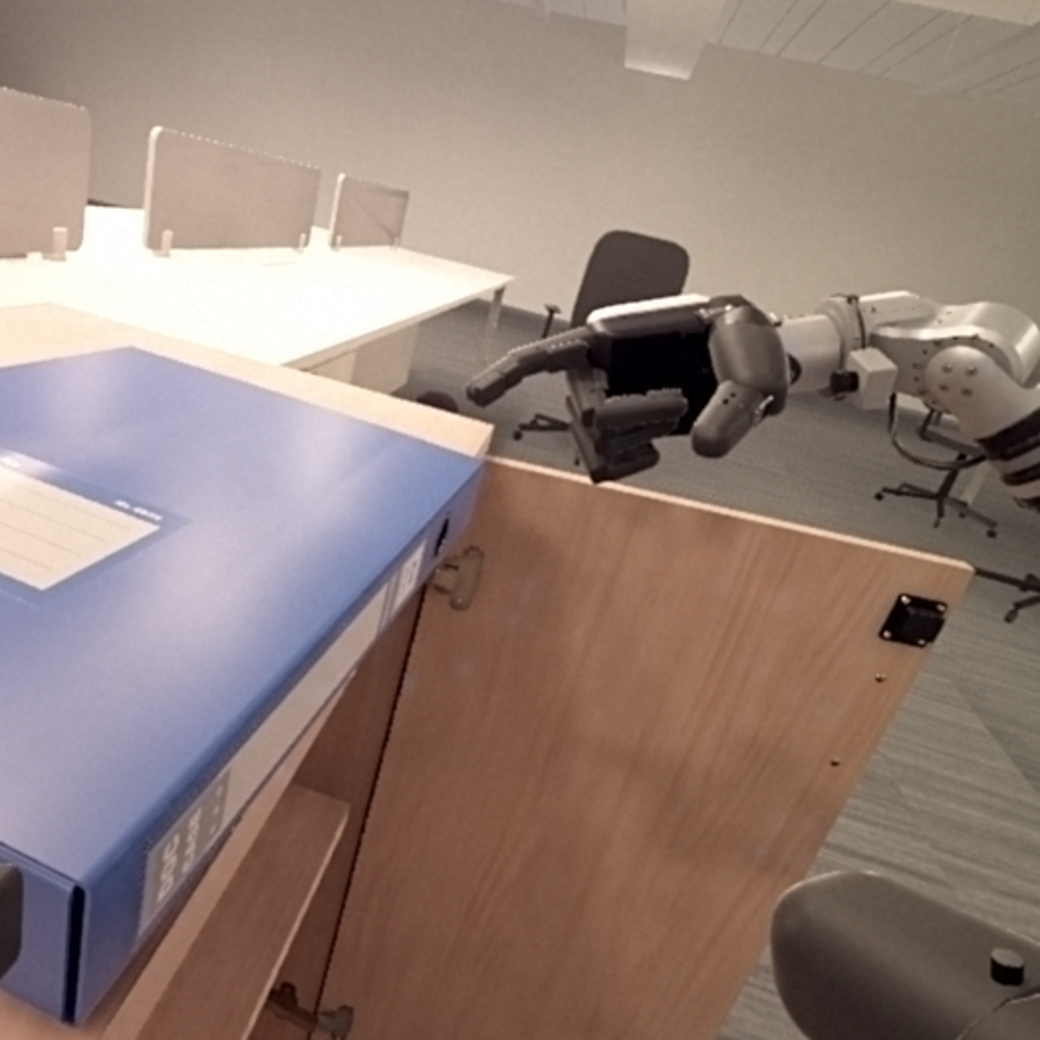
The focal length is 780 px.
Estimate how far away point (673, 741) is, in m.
0.736
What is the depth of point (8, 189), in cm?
150.1
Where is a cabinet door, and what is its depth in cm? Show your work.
Pixel: (520, 838)
Edge pixels: (381, 762), (807, 872)
Apparent size = sqrt((807 - 381)^2 + (872 - 762)^2) = 440 px
Real size ≈ 44.5 cm
Distance from the camera = focal length * real size / apparent size = 780 * 44.5 / 440 = 78.9 cm
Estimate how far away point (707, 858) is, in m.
0.787
